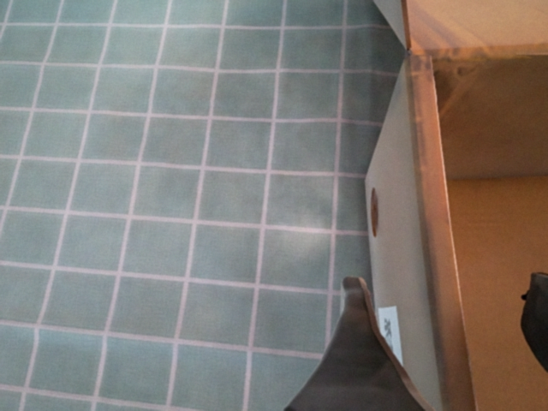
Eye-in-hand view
Query: At what distance from the camera does point (330, 223) appear in centimeters? Roughly is fine. Digits only.
Result: 25
Query: Does the camera see point (56, 187) from a shorter distance than point (472, 126)? Yes or no?
Result: No
Query: How far off is point (8, 41) from whoever took this picture in centimeters? Roughly is fine. Digits only.
Result: 31
Query: is point (296, 372) nearer to camera compared to point (143, 130)
Yes or no?
Result: Yes
